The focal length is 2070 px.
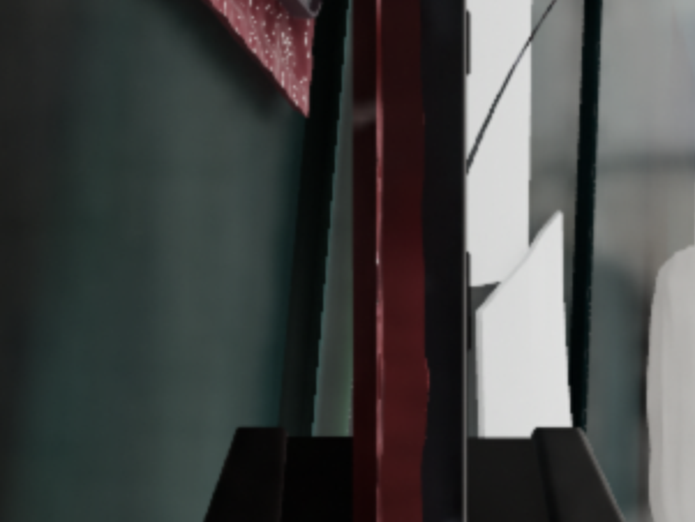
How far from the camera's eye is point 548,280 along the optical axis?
767mm

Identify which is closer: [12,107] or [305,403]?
[12,107]

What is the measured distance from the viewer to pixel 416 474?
0.490 ft

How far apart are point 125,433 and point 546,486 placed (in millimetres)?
206

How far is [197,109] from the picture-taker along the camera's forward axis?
412 mm

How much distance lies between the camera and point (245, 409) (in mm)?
441

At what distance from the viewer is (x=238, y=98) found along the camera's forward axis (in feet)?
1.435

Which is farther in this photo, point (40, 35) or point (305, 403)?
point (305, 403)

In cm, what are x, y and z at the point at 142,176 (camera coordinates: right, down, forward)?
(-3.8, -1.6, 38.2)

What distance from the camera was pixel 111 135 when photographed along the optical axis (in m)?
0.368

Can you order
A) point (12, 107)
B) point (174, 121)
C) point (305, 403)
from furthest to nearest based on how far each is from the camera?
point (305, 403), point (174, 121), point (12, 107)

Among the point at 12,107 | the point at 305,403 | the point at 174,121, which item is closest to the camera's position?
the point at 12,107

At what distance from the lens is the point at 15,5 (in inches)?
12.91

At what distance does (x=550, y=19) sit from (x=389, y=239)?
658 mm

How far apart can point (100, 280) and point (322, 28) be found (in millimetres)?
147

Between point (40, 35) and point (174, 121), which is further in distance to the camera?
point (174, 121)

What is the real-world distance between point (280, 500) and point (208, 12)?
255mm

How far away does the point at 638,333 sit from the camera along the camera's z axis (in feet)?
3.294

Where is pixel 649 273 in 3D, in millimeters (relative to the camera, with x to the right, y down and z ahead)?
(154, 6, 1051)

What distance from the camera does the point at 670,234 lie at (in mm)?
1145

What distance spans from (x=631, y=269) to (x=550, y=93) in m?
0.207

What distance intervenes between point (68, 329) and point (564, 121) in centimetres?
50.1

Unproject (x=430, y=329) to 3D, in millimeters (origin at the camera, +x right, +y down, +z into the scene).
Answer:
(6, 5, 160)
